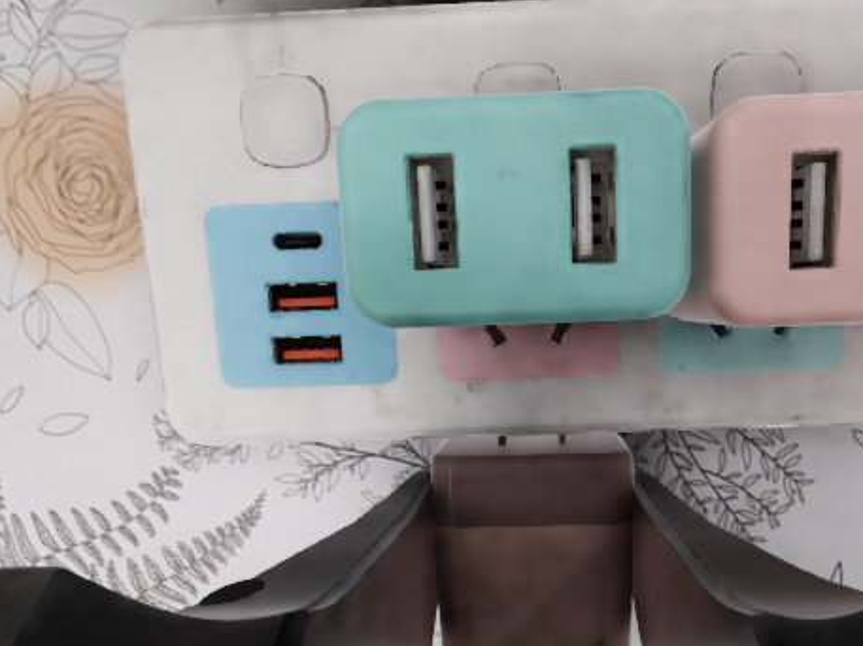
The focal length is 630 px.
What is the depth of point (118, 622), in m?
0.039
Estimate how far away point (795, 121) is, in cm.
6.9
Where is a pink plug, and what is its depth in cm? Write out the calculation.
Position in the image: (503, 516)
Edges: (434, 552), (632, 549)
Apparent size = sqrt((632 - 434)**2 + (552 - 549)**2) = 198 px
Physical size ~ 4.0 cm
Depth = focal length * physical size / apparent size = 630 * 4.0 / 198 = 12.7 cm
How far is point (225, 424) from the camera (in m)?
0.123
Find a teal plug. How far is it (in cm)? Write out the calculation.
Position in the image: (539, 178)
Edges: (340, 217), (691, 200)
Apparent size = sqrt((691 - 340)**2 + (217 - 200)**2) = 351 px
Physical size ~ 3.9 cm
Depth = focal length * physical size / apparent size = 630 * 3.9 / 351 = 7.0 cm
